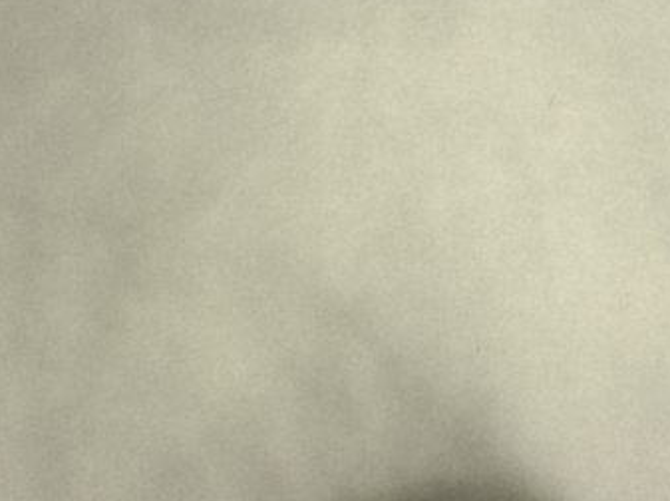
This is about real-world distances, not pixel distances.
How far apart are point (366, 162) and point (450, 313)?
0.088ft

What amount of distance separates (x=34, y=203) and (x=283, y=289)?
0.036 meters

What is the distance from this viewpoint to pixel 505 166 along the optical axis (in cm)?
10.8

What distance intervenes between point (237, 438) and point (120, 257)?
1.44 inches

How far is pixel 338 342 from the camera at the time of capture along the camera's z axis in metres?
0.126

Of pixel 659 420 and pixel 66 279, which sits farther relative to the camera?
pixel 659 420

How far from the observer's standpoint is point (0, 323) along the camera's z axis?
0.275ft

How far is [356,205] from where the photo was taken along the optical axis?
11.1cm

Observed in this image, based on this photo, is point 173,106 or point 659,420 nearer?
point 173,106

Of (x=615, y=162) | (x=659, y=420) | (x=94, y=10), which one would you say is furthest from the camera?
(x=659, y=420)

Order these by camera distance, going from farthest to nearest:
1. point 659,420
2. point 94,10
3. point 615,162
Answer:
1. point 659,420
2. point 615,162
3. point 94,10

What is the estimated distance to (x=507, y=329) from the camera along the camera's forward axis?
12.7 cm

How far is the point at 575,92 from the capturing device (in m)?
0.100

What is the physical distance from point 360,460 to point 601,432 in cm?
3.1

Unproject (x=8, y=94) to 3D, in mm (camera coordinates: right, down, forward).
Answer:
(-23, -11, 78)

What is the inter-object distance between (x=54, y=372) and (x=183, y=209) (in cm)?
1.8

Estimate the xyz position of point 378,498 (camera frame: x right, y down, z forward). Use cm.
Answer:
(0.6, 3.4, 15.5)

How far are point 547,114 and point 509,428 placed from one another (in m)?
0.053

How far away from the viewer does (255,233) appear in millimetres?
107

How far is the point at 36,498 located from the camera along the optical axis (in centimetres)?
9.0

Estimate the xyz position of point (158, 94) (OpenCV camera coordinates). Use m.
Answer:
(-0.014, -0.012, 0.090)

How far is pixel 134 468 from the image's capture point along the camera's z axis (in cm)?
10.8
